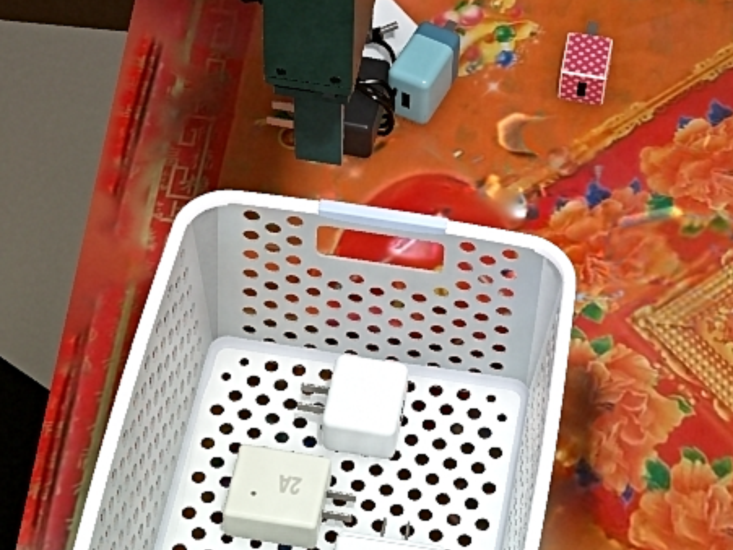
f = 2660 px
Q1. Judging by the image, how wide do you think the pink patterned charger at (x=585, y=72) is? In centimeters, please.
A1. 3

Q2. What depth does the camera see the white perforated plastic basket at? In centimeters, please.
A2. 141

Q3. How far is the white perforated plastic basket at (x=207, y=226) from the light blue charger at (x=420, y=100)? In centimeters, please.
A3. 21

